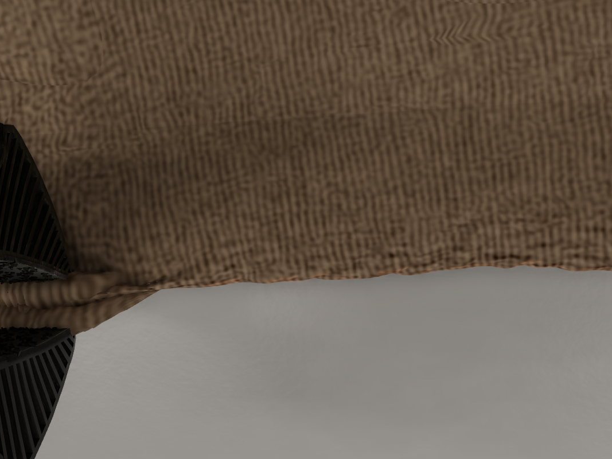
**Question:** How far apart, point to point, are the spot at pixel x=540, y=15 and the spot at pixel x=223, y=152 (metres)? Just the number.
**Answer:** 0.079

**Question:** Need depth of the spot at pixel x=385, y=65 from the camera. (in metres) Just the number.
**Answer:** 0.184

**Question:** Need depth of the spot at pixel x=123, y=291 from the camera. (in metres) Just the number.
**Answer:** 0.199

